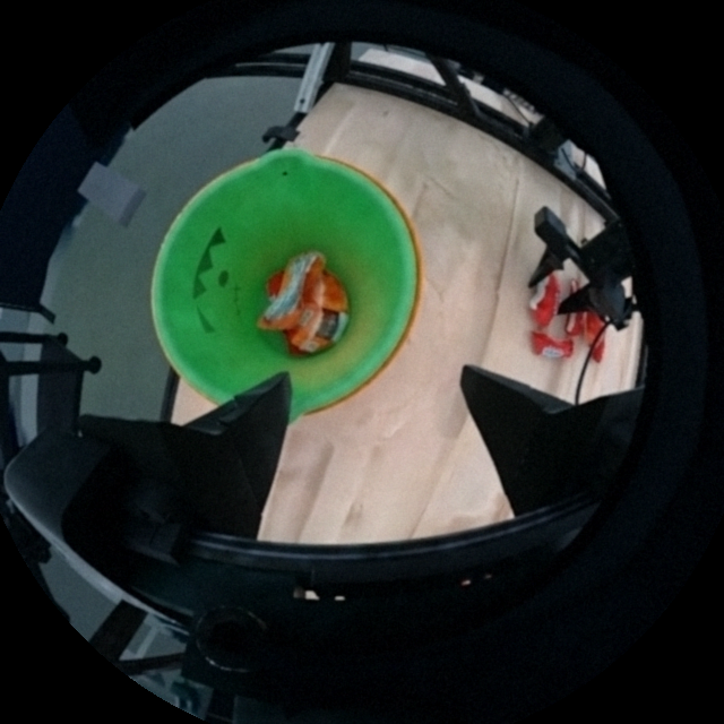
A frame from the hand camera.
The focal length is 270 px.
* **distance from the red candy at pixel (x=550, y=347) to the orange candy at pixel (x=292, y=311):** 31cm
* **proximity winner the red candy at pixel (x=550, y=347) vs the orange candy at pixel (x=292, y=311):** the orange candy
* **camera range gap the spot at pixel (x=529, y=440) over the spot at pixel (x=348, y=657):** 6cm
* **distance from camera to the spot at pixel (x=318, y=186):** 16cm
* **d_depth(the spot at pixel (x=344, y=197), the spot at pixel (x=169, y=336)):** 3cm
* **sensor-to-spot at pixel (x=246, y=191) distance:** 15cm
